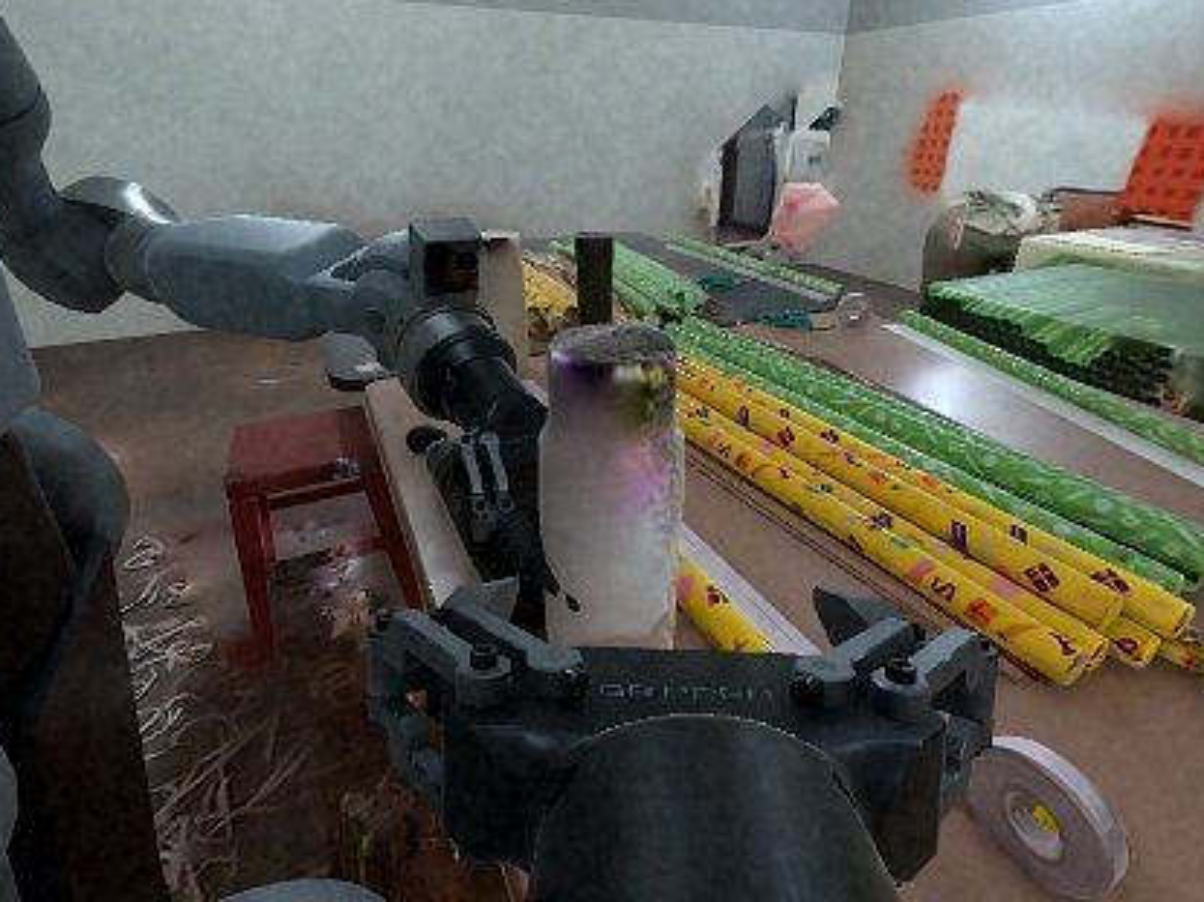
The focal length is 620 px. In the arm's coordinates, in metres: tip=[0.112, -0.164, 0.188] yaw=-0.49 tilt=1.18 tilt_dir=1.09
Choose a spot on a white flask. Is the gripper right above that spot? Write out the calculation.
White flask: at (596, 514)
Spot straight below the gripper: (647, 865)
Offset right in the image ~ -0.027 m
Offset up in the image ~ 0.041 m
Image right, in the arm's axes = (cos(yaw), sin(yaw)) = (cos(-0.49), sin(-0.49)) = (0.882, -0.471)
Image up, in the arm's axes = (-sin(yaw), cos(yaw)) = (0.471, 0.882)
Move = offset right * image right + offset up * image up = -0.027 * (0.882, -0.471) + 0.041 * (0.471, 0.882) = (-0.005, 0.049) m
Goal = tip + move = (0.112, -0.164) + (-0.005, 0.049) = (0.107, -0.115) m
Distance to move = sqrt((-0.005)**2 + 0.049**2) = 0.049 m
Lined up (within 0.02 m)? 0.049 >= 0.02, so no
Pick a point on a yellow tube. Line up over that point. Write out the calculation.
Yellow tube: at (973, 543)
Spot straight below the gripper: (647, 865)
Offset right in the image ~ 0.258 m
Offset up in the image ~ 0.230 m
Image right, in the arm's axes = (cos(yaw), sin(yaw)) = (cos(-0.49), sin(-0.49)) = (0.882, -0.471)
Image up, in the arm's axes = (-sin(yaw), cos(yaw)) = (0.471, 0.882)
Move = offset right * image right + offset up * image up = 0.258 * (0.882, -0.471) + 0.230 * (0.471, 0.882) = (0.336, 0.081) m
Goal = tip + move = (0.112, -0.164) + (0.336, 0.081) = (0.448, -0.083) m
Distance to move = sqrt(0.336**2 + 0.081**2) = 0.346 m
Lined up before moving (within 0.02 m)? 0.346 >= 0.02, so no
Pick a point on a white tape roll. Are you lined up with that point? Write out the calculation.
White tape roll: at (1103, 848)
Spot straight below the gripper: (647, 865)
Offset right in the image ~ 0.200 m
Offset up in the image ~ -0.012 m, ignoring height (the point only appears above the landing spot because of the viewpoint)
Image right, in the arm's axes = (cos(yaw), sin(yaw)) = (cos(-0.49), sin(-0.49)) = (0.882, -0.471)
Image up, in the arm's axes = (-sin(yaw), cos(yaw)) = (0.471, 0.882)
Move = offset right * image right + offset up * image up = 0.200 * (0.882, -0.471) + (-0.012) * (0.471, 0.882) = (0.171, -0.105) m
Goal = tip + move = (0.112, -0.164) + (0.171, -0.105) = (0.283, -0.269) m
Distance to move = sqrt(0.171**2 + (-0.105)**2) = 0.201 m
Lined up (within 0.02 m)? 0.201 >= 0.02, so no
